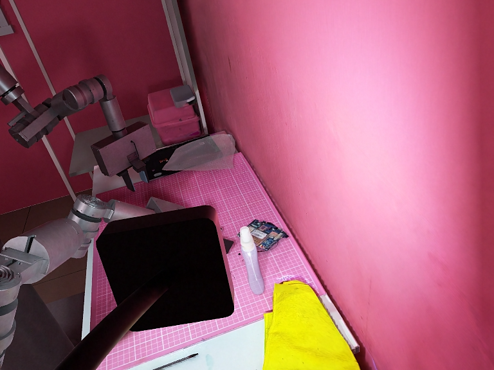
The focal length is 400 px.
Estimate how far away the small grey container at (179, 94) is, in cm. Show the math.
Physical span ≈ 9.0 cm
Edges: (172, 99), (193, 93)
Apparent span = sqrt((193 - 172)^2 + (99 - 93)^2) = 22 px
Distance from the camera = focal length * physical span / apparent span = 400 * 9.0 / 22 = 163.6 cm
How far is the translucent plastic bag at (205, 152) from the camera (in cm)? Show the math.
Physical span ≈ 20.2 cm
Edges: (171, 155), (235, 150)
Apparent span = sqrt((235 - 171)^2 + (155 - 150)^2) = 64 px
Distance from the camera = focal length * physical span / apparent span = 400 * 20.2 / 64 = 126.2 cm
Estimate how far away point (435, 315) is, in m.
0.424
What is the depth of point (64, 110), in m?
1.003
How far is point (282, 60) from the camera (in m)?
0.656
